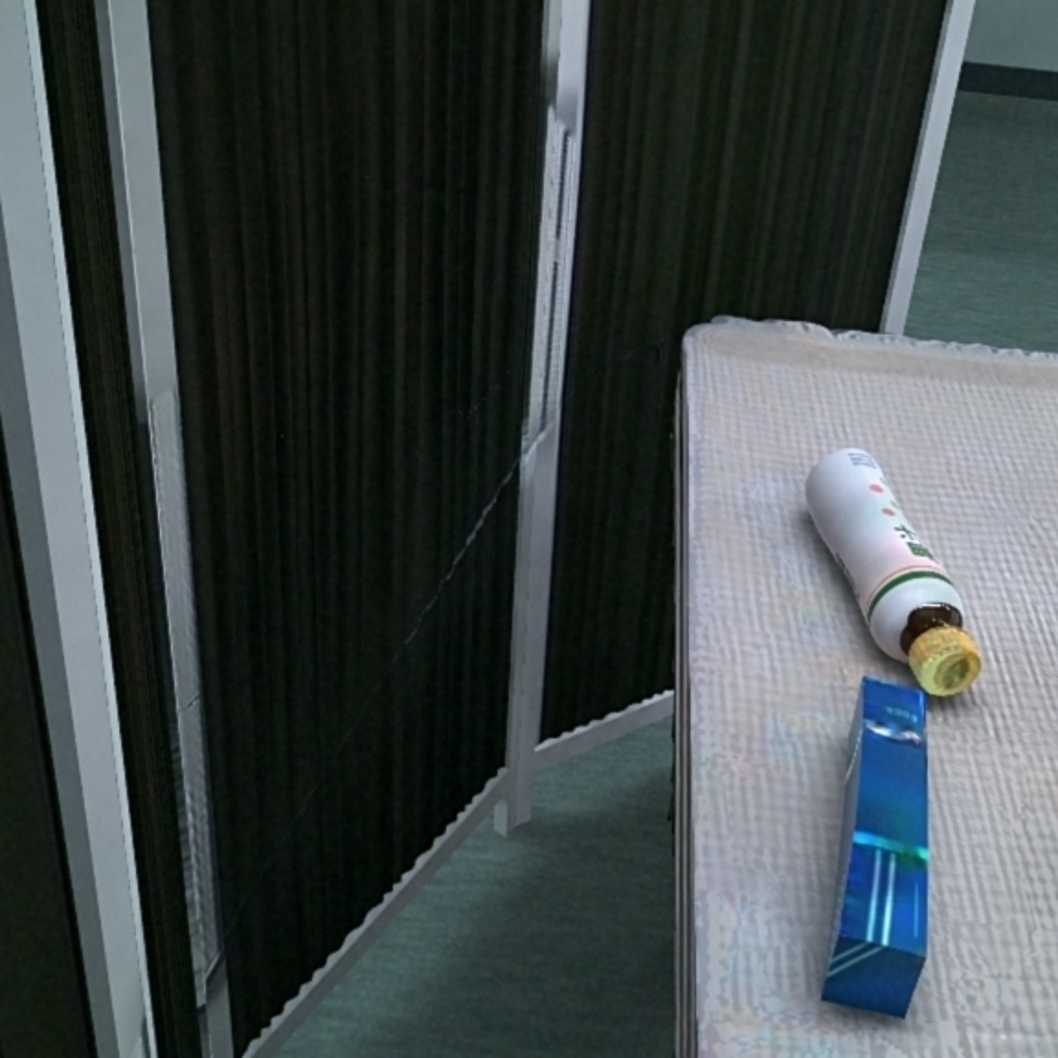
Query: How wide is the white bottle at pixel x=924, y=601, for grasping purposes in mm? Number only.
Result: 54
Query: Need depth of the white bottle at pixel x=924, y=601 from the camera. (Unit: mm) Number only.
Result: 947
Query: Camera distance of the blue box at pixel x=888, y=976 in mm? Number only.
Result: 732
